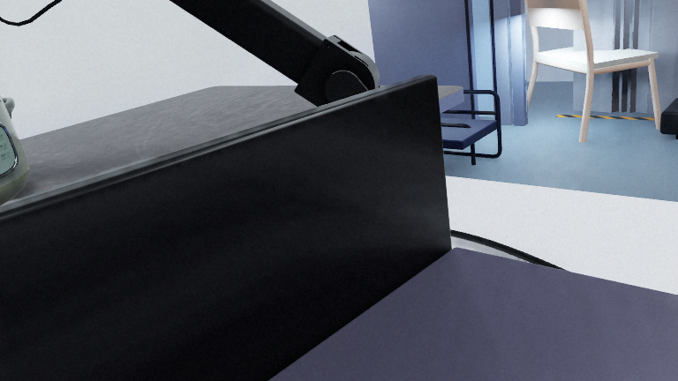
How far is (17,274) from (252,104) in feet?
3.276

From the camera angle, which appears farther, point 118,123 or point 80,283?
point 118,123

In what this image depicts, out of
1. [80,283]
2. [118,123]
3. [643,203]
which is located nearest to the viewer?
[80,283]

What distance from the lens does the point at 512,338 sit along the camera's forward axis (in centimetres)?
25.9

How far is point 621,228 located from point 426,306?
0.197 meters

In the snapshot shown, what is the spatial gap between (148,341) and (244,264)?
0.050m

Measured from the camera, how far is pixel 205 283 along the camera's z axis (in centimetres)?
22.8

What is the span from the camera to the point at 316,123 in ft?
0.862

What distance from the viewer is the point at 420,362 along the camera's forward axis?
0.251 m

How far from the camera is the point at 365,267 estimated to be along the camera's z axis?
11.86 inches

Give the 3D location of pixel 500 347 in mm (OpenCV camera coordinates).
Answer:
(74, 72, 254)

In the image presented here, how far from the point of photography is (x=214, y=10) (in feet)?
1.751

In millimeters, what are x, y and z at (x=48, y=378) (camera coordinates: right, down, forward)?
(-98, 64, 187)

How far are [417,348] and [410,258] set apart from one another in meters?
0.077

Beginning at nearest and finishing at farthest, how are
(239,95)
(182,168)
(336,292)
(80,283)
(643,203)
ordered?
(80,283) < (182,168) < (336,292) < (643,203) < (239,95)

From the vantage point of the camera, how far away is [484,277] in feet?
1.038

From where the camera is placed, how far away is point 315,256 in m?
0.273

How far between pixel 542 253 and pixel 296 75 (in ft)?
0.940

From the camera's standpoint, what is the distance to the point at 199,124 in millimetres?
1031

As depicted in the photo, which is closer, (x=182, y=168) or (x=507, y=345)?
(x=182, y=168)

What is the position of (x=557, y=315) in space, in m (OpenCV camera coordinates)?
(0.107, 0.061, 0.271)

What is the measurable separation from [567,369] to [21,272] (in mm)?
210

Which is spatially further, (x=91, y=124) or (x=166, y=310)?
(x=91, y=124)
